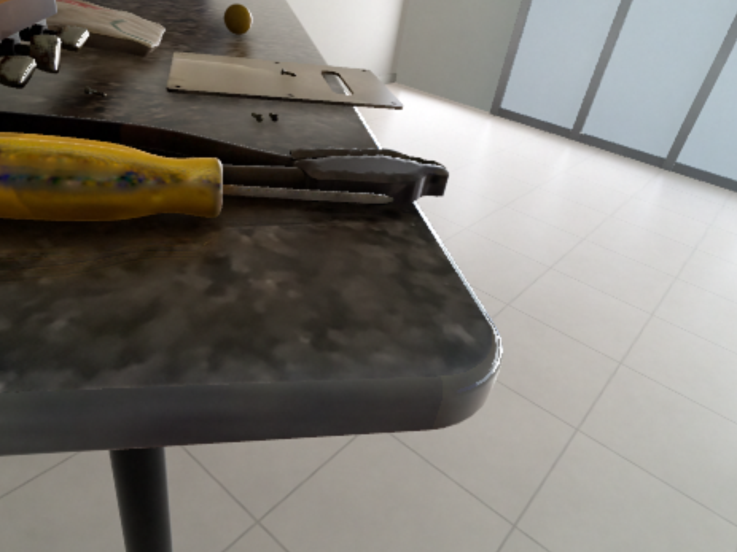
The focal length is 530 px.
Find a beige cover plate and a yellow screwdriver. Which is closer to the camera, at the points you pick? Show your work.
Beige cover plate: at (252, 77), depth ≈ 33.4 cm
Yellow screwdriver: at (43, 177), depth ≈ 15.4 cm
Compare the depths: 15.4 < 33.4
Answer: yellow screwdriver
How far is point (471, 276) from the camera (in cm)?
165.1
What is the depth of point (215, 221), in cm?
18.2
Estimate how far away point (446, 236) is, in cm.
185.0
